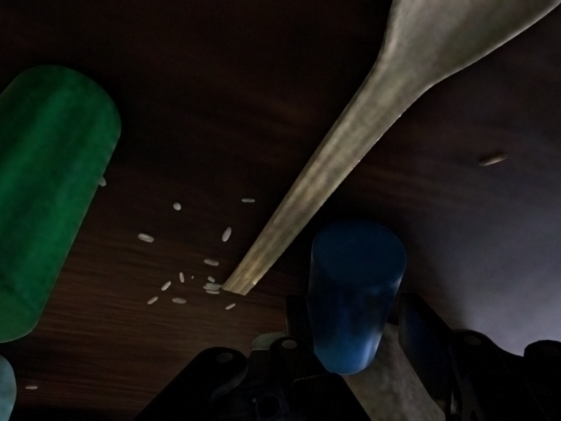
Question: Compute the distance from the fingertips to the surface at (81, 324).
(A) 7.7 centimetres
(B) 12.3 centimetres
(C) 4.8 centimetres
Answer: (B)

Question: Report the distance the surface at (478, 305) lies ahead of the fingertips along the gripper's heading.
(A) 1.8 centimetres
(B) 3.9 centimetres
Answer: (A)

Question: Relative to where the hand is now, is the surface at (478, 305) left or right?
(A) left
(B) right
Answer: (B)

